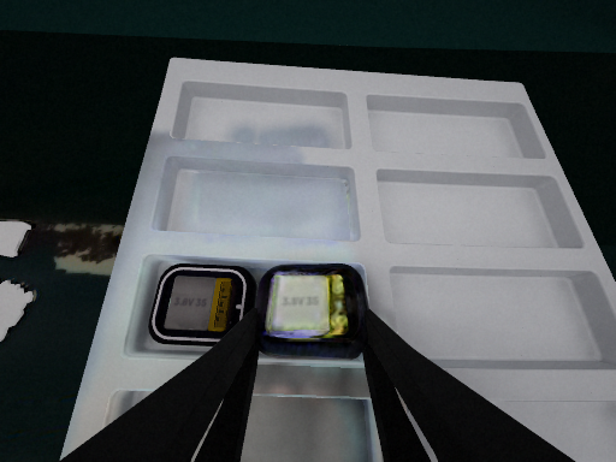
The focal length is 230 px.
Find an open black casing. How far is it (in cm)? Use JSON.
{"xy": [300, 326], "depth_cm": 9.4}
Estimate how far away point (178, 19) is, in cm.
29.9
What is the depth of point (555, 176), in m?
0.139
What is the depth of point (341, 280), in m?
0.106
